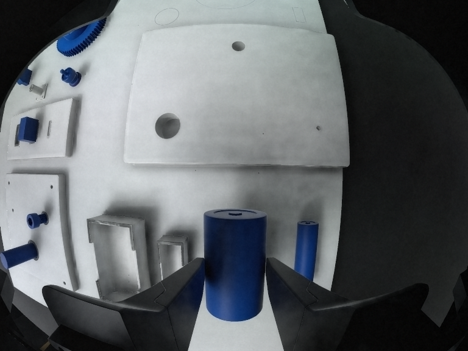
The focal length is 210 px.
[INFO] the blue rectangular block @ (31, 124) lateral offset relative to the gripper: Left by 185 mm.
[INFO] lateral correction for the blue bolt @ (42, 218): Left.
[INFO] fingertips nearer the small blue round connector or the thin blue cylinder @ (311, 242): The thin blue cylinder.
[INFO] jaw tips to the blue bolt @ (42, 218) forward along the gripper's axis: 18 mm.
